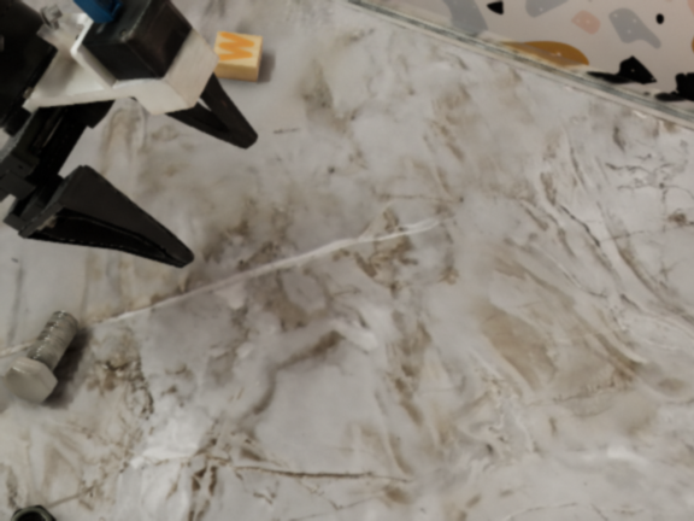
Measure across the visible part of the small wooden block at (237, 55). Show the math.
Actual size ≈ 3.1 cm
Opposite edges: (234, 79), (240, 33)
Apparent size = √((240 - 234)² + (79 - 33)²) = 46 px
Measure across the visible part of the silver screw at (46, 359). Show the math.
Actual size ≈ 5.1 cm
Opposite edges: (15, 396), (78, 322)
Apparent size = √((78 - 15)² + (396 - 322)²) = 97 px
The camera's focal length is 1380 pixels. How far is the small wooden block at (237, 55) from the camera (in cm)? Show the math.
Distance = focal length × actual size / apparent size = 1380 × 3.1 / 46 = 93.0 cm
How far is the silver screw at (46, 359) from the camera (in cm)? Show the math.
Distance = focal length × actual size / apparent size = 1380 × 5.1 / 97 = 72.6 cm
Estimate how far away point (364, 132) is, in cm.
87.3
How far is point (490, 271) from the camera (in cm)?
81.7
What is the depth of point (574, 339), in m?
0.794
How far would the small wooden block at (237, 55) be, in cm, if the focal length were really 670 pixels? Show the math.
Distance = focal length × actual size / apparent size = 670 × 3.1 / 46 = 45.2 cm
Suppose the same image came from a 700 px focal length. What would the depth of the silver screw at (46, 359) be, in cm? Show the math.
Distance = focal length × actual size / apparent size = 700 × 5.1 / 97 = 36.8 cm
